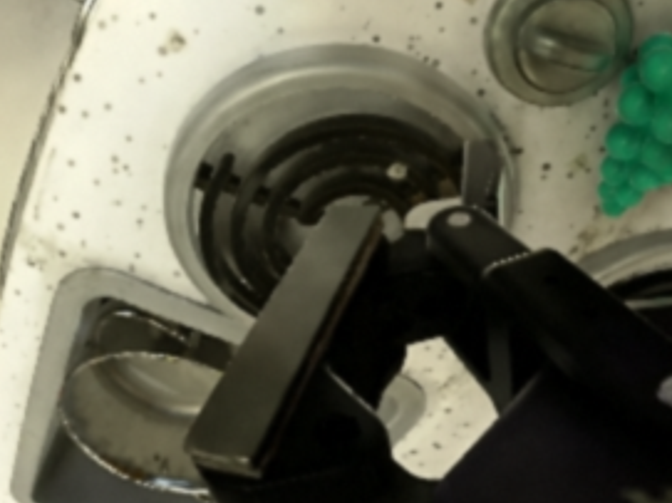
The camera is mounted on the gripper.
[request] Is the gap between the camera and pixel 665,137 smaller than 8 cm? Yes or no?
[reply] No.
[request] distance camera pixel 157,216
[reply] I'd estimate 25.8 cm.
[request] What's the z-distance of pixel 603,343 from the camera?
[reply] It's about 7.6 cm away.
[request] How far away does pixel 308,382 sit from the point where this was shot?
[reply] Roughly 8.6 cm from the viewpoint.
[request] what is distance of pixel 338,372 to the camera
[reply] Maybe 9.6 cm.
